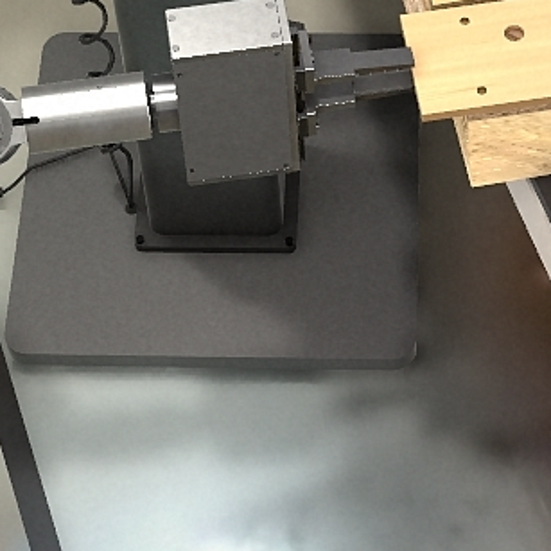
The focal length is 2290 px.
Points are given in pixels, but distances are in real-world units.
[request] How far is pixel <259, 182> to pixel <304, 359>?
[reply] The distance from pixel <259, 182> to pixel <304, 359> is 0.21 meters.
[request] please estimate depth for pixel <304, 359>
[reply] The depth of pixel <304, 359> is 2.66 meters.
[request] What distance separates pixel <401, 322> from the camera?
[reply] From the viewpoint of this photo, pixel <401, 322> is 2.68 meters away.
